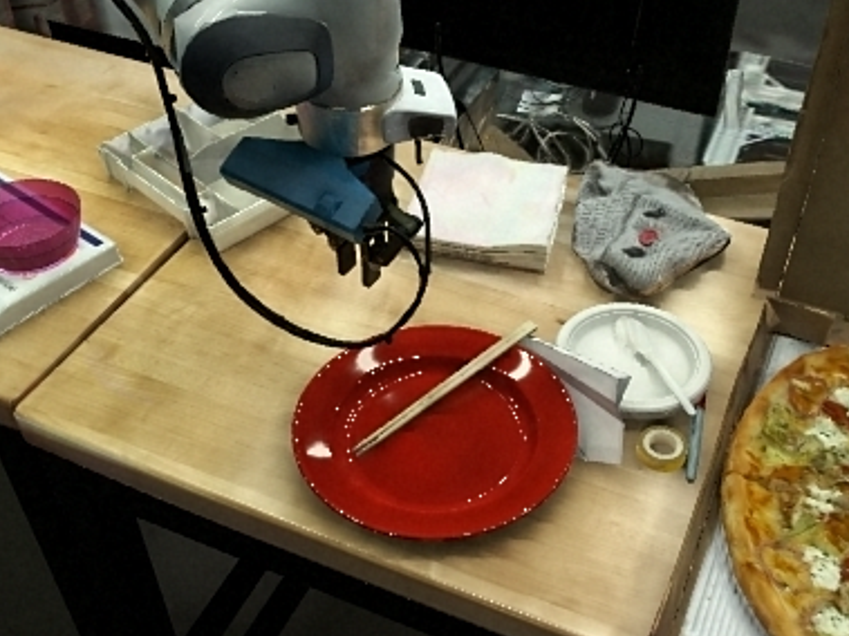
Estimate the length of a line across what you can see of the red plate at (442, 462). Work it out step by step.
Real size: about 25.8 cm
Opposite edges: (291, 433), (577, 433)
Size in pixels = 577 - 291 = 286 px
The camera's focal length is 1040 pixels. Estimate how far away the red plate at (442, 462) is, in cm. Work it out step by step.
Depth = focal length * real size / size in pixels = 1040 * 25.8 / 286 = 93.8 cm
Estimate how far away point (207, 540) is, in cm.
100.5
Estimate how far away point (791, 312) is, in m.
1.05
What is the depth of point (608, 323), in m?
1.07
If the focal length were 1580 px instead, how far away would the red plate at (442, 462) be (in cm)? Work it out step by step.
Depth = focal length * real size / size in pixels = 1580 * 25.8 / 286 = 142.5 cm
